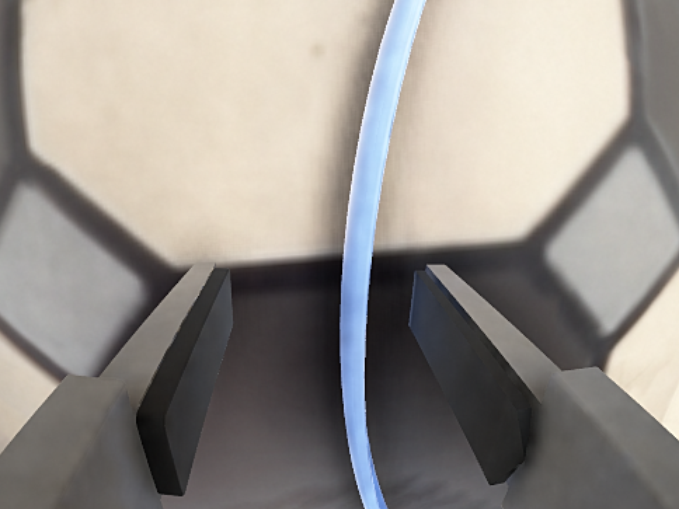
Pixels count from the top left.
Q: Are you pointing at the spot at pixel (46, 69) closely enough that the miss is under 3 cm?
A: nope
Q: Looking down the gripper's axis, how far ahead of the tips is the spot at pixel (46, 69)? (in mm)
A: approx. 10 mm
